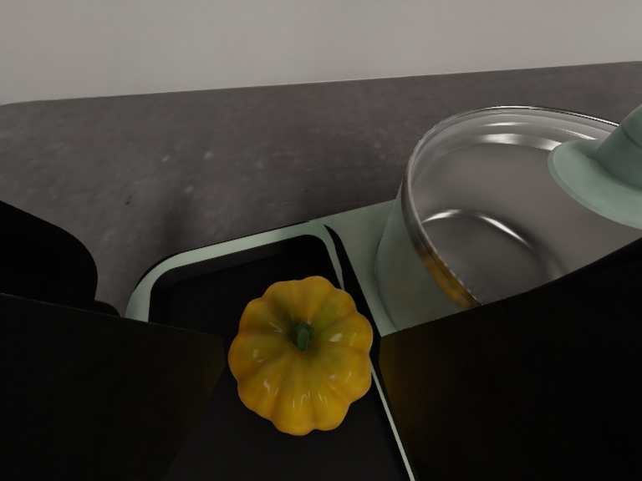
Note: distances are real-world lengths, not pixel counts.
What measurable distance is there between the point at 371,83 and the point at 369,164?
228 millimetres

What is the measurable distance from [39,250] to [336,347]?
176mm

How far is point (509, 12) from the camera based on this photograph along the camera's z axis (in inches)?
15.74

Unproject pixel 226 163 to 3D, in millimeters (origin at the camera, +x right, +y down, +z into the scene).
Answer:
(-136, -112, 338)

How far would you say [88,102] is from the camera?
16.88 inches

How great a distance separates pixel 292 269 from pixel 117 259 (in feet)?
0.691

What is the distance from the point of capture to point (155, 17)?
359 millimetres

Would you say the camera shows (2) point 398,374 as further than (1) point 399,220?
No

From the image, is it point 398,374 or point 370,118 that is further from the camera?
point 370,118

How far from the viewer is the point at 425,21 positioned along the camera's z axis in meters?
0.398

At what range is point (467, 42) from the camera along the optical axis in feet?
1.412

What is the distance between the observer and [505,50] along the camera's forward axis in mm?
449

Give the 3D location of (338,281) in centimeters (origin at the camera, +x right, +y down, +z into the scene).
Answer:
(1.4, 3.2, 18.3)

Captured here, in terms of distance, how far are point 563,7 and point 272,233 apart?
63.8cm

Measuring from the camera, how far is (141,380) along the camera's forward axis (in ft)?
0.148

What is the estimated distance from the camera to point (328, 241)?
0.661ft

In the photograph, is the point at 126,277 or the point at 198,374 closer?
the point at 198,374
